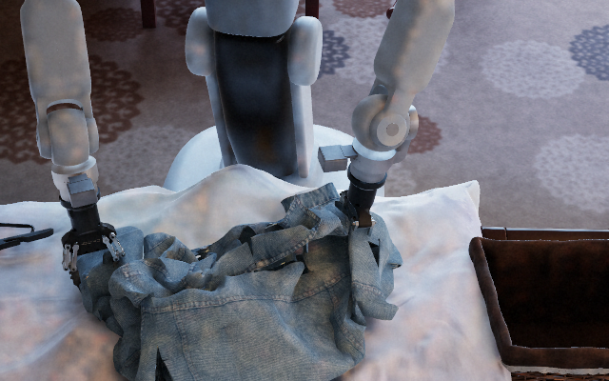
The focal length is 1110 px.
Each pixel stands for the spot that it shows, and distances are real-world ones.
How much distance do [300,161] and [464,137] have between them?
0.915 m

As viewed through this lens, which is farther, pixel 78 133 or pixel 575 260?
pixel 575 260

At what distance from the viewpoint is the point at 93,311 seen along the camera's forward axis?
75.18 inches

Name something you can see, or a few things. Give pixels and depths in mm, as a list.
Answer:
- black clothes hanger [8, 240]: 2101 mm

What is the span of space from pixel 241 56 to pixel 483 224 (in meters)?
1.096

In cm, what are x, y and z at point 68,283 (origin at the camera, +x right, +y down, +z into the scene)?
(-43.5, 17.1, 204.3)

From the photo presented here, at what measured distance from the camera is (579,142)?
3.364 metres

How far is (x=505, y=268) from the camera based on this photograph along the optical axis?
6.887 feet

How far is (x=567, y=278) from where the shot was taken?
6.956 ft

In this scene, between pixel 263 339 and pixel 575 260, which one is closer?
pixel 263 339

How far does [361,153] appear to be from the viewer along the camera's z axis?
6.092ft

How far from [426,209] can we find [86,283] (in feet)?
2.244

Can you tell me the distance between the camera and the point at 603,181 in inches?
127.00

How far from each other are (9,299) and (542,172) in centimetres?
177.0

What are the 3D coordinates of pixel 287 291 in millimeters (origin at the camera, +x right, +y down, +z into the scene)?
(-28, 171, 1875)

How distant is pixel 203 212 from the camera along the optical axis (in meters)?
2.151

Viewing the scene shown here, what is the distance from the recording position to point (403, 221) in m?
2.172

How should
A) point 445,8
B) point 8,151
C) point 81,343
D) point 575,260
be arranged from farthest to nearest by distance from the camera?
point 8,151, point 575,260, point 81,343, point 445,8
